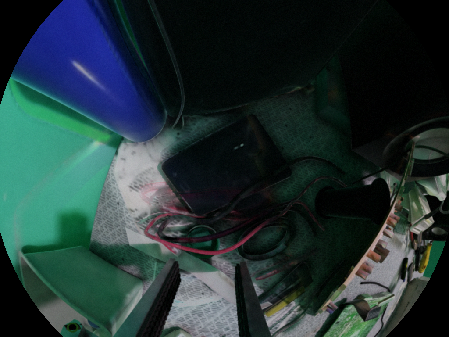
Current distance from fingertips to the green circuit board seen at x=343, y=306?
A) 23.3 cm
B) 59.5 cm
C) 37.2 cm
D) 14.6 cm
A
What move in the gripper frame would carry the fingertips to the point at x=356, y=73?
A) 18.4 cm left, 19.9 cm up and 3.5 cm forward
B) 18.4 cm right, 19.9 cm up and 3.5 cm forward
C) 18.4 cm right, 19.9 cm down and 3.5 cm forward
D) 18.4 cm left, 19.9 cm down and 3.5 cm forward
B
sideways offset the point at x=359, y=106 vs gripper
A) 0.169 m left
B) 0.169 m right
B
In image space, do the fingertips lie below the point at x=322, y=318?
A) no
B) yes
A
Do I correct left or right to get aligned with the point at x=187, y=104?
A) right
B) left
B
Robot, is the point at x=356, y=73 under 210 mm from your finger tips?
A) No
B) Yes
A
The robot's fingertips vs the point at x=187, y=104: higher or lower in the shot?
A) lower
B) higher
A
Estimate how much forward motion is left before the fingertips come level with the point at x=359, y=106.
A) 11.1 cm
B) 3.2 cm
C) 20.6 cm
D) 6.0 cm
B
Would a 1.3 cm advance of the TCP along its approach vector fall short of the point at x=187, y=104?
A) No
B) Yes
B
